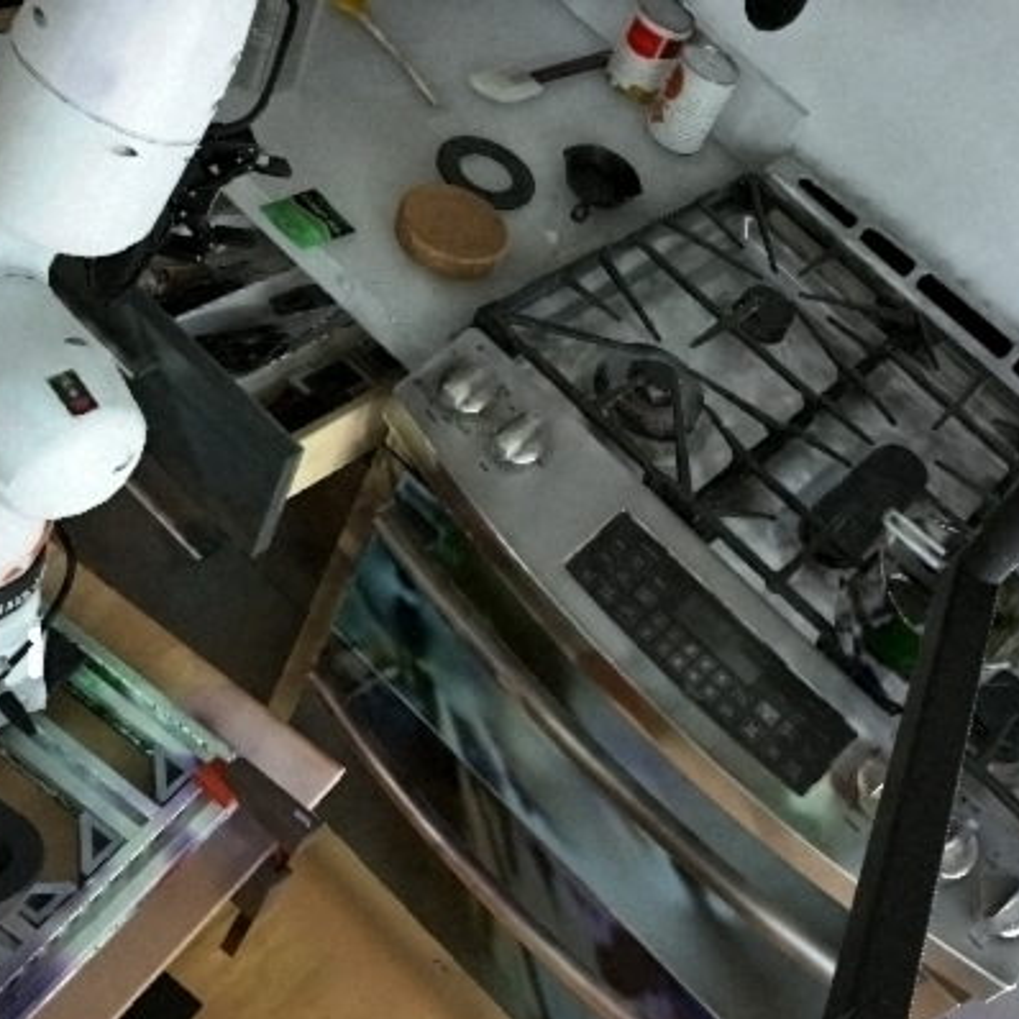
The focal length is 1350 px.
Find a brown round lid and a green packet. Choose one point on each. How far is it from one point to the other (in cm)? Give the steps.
Brown round lid: at (459, 241), depth ≈ 136.9 cm
Green packet: at (305, 216), depth ≈ 133.6 cm
Offset in the image plane ≈ 14.9 cm
Depth offset = 136.9 - 133.6 = 3.3 cm
Distance = √(offset in the image plane² + depth offset²) = √(14.9² + 3.3²) = 15.3 cm
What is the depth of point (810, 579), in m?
1.367
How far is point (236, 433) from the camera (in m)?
1.243
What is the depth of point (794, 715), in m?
1.197
